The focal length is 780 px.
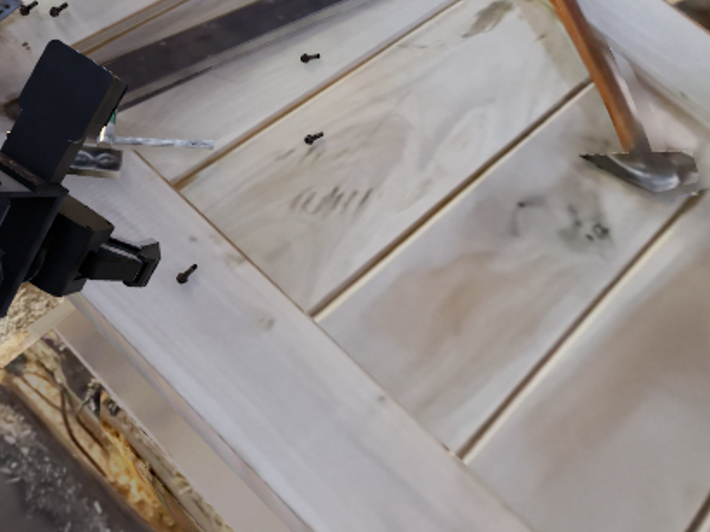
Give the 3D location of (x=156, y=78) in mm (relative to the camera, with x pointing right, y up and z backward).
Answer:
(-209, 196, -805)

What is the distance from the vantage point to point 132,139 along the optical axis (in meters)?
0.75

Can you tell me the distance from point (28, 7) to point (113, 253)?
40.7 cm

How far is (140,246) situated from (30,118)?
0.15m

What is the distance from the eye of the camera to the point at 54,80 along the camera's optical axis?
0.44m

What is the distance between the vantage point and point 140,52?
81.7 centimetres

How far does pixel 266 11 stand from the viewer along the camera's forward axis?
0.90 m

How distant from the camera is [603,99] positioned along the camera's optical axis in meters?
0.99

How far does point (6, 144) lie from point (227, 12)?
491 mm

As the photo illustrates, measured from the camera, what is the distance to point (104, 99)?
0.44 metres

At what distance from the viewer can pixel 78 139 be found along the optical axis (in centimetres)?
44.3

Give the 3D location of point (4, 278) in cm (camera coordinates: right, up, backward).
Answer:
(-22.2, -0.8, -47.2)

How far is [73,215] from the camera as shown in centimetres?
50.4

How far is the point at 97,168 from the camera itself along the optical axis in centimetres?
71.5

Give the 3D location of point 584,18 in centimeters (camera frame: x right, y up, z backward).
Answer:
(27.8, 30.5, -102.2)
